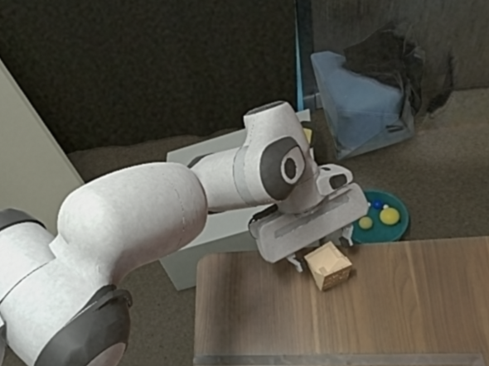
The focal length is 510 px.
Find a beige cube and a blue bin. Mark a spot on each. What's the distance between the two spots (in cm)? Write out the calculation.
Beige cube: pixel (326, 263), depth ≈ 89.0 cm
Blue bin: pixel (379, 112), depth ≈ 172.6 cm
Difference across the image ≈ 61.6 cm
Depth difference = 172.6 - 89.0 = 83.6 cm
Total distance = sqrt(difference across the image^2 + depth difference^2) = sqrt(61.6^2 + 83.6^2) = 103.8 cm
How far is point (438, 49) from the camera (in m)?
1.97
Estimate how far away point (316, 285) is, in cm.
93.8
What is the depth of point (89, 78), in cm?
204.7
